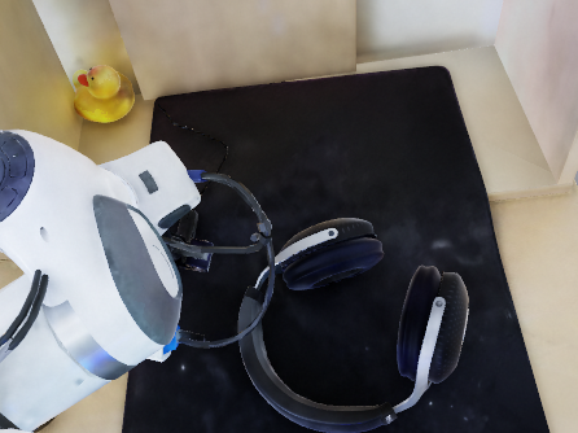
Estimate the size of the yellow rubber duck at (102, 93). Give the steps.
Actual size ≈ 8.1 cm
Opposite edges: (75, 93), (134, 93)
Size in pixels = 134 - 75 = 59 px
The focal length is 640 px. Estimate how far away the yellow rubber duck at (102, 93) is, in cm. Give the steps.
Distance = focal length · actual size / size in pixels = 640 · 8.1 / 59 = 87.9 cm
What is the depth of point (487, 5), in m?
0.88
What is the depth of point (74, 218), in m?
0.41
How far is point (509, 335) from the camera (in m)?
0.65
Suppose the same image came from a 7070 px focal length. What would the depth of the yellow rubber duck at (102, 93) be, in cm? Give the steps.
Distance = focal length · actual size / size in pixels = 7070 · 8.1 / 59 = 970.6 cm
